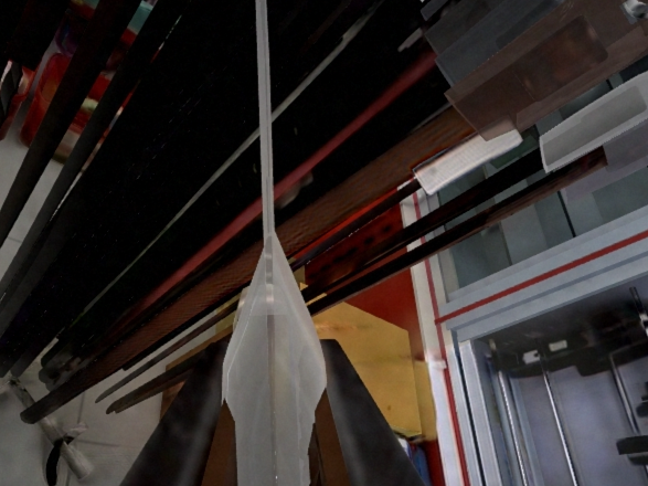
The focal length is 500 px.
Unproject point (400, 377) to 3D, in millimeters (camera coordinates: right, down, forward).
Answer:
(210, 380, 1380)

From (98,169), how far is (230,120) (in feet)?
0.465

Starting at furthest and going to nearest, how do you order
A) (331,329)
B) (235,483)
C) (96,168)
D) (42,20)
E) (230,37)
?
1. (331,329)
2. (42,20)
3. (96,168)
4. (230,37)
5. (235,483)

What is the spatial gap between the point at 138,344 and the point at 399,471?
2.379 ft

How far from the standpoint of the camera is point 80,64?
1.899 feet

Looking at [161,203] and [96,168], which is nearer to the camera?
[96,168]

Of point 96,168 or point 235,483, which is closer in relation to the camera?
point 235,483

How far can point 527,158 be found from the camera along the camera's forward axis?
0.544 metres

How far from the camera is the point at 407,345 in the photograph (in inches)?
58.27

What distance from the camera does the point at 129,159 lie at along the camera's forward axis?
1.485ft

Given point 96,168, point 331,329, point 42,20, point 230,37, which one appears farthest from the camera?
point 331,329

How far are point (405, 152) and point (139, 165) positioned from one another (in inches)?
10.24

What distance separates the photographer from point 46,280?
2.204ft

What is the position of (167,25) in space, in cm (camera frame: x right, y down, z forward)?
(-16.7, -22.4, 54.0)

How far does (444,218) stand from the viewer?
0.583m

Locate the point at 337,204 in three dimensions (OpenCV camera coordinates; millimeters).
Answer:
(10, -33, 473)

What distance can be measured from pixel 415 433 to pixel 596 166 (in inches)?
39.94

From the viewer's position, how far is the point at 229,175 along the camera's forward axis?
0.624 m

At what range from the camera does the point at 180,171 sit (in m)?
0.579

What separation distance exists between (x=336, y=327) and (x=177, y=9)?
90.3 centimetres

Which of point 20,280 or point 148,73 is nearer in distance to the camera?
point 148,73

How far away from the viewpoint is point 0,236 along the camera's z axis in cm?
79.8

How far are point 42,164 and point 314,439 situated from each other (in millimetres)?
742
